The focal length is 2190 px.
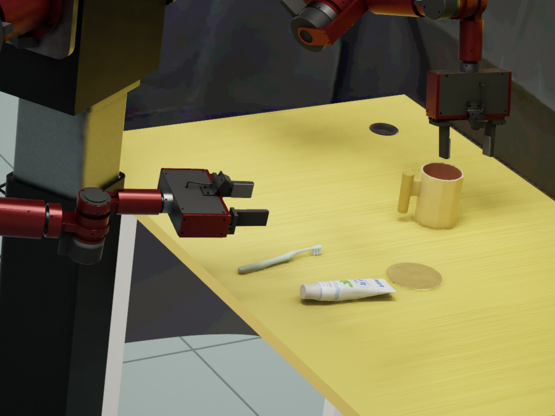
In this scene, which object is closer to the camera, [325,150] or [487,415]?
[487,415]

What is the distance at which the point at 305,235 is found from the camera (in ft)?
12.924

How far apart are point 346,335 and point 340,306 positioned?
0.326ft

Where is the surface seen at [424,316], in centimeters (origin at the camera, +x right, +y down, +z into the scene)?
(24.9, 18.5, 371.5)

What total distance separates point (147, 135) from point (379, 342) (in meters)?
0.845

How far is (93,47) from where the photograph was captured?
3.695 metres

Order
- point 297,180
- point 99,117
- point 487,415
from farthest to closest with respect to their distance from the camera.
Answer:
point 297,180 > point 99,117 > point 487,415

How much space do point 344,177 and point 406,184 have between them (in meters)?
0.219

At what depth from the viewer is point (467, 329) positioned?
3.691 metres

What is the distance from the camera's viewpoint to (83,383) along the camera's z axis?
407.0cm

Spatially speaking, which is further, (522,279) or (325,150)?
(325,150)

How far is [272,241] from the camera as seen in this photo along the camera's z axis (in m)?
3.903

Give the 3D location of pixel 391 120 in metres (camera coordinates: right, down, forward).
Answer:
(0.233, -0.179, 4.461)

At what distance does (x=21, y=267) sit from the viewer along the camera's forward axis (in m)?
3.954

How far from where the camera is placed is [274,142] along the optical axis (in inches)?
168.93

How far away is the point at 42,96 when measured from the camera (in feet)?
12.222

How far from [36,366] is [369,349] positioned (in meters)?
0.735
